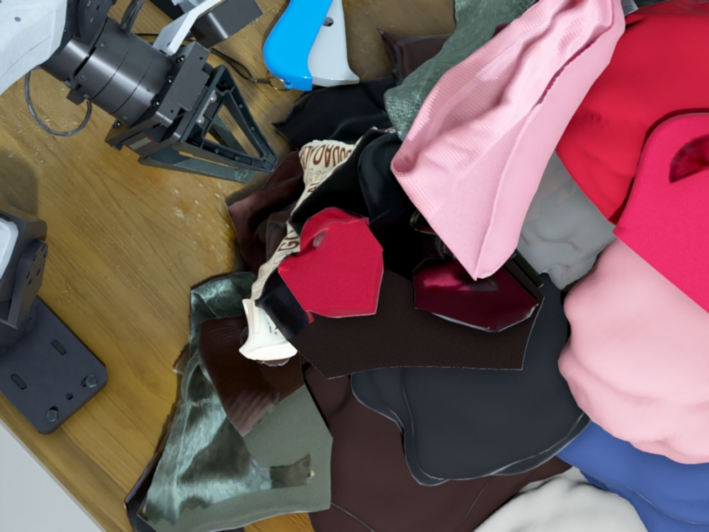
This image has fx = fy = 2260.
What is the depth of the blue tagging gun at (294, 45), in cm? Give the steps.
True size: about 6.7 cm
Edges: (263, 51), (345, 38)
Apparent size = sqrt((345 - 263)^2 + (51 - 38)^2) = 83 px
Distance = focal length * true size / apparent size = 2260 * 6.7 / 83 = 182.4 cm
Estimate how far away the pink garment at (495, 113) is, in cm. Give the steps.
True size: about 9.4 cm
Edges: (435, 83), (556, 144)
Apparent size = sqrt((556 - 435)^2 + (144 - 83)^2) = 136 px
Distance = focal length * true size / apparent size = 2260 * 9.4 / 136 = 156.2 cm
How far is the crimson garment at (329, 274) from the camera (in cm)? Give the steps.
True size: about 7.6 cm
Edges: (322, 315), (341, 209)
Apparent size = sqrt((341 - 322)^2 + (315 - 209)^2) = 108 px
Distance = focal length * true size / apparent size = 2260 * 7.6 / 108 = 159.0 cm
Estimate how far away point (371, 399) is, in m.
1.621
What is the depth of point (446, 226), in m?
1.542
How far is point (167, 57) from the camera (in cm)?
159.2
